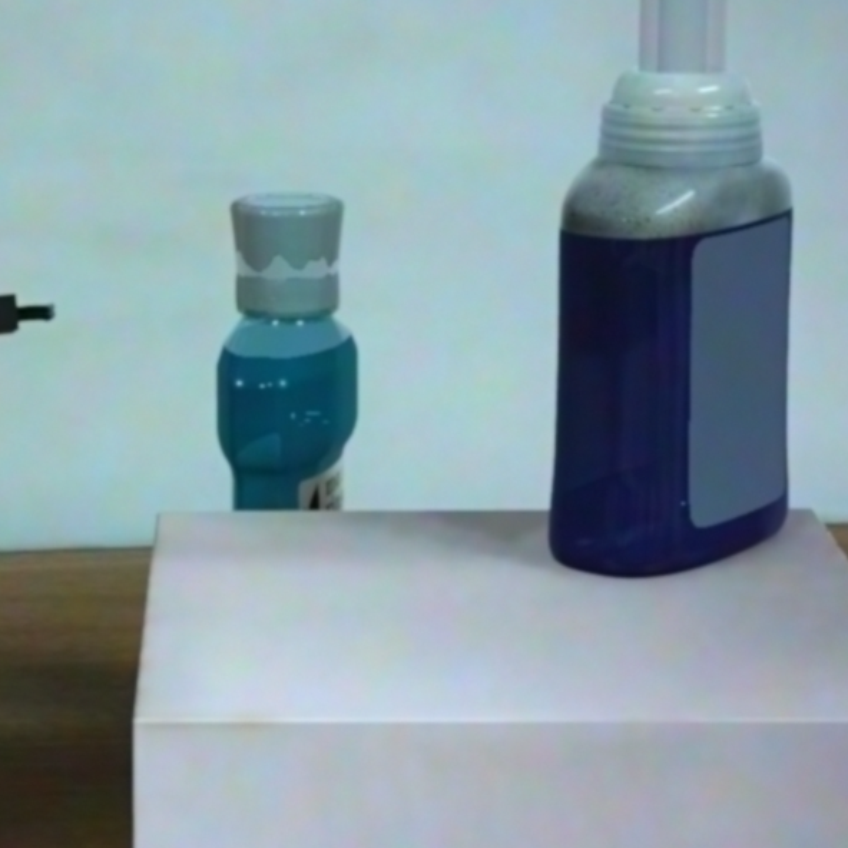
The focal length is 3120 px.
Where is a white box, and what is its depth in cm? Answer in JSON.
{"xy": [765, 798], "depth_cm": 71.3}
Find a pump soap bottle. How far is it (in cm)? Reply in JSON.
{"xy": [704, 436], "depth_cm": 81.6}
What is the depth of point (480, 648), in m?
0.77
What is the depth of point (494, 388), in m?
1.21
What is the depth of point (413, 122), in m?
1.18
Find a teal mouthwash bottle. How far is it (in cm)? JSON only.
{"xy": [262, 391], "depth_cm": 91.7}
